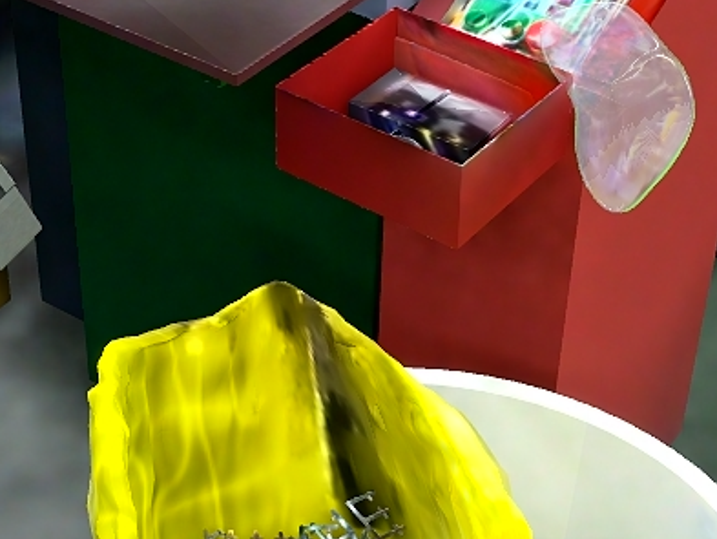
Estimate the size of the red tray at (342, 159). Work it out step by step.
Real span ≈ 23.6 cm
Opposite edges: (305, 66), (541, 175)
Span in the image = sqrt((541 - 305)^2 + (175 - 66)^2) = 260 px
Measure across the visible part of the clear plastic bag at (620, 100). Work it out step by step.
Real span ≈ 10.8 cm
Opposite edges: (576, 115), (689, 79)
Span in the image = sqrt((689 - 576)^2 + (115 - 79)^2) = 119 px
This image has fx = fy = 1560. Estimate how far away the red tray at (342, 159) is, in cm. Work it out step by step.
Distance = focal length * real span / span in the image = 1560 * 23.6 / 260 = 141.6 cm
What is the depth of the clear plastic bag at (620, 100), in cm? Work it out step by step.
Distance = focal length * real span / span in the image = 1560 * 10.8 / 119 = 141.6 cm
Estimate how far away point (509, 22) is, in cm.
149.4
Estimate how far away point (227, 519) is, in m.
1.33
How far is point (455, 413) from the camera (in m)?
1.28
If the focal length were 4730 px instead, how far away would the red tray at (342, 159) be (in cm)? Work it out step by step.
Distance = focal length * real span / span in the image = 4730 * 23.6 / 260 = 429.3 cm
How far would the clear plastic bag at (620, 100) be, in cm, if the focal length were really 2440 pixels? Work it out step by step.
Distance = focal length * real span / span in the image = 2440 * 10.8 / 119 = 221.4 cm
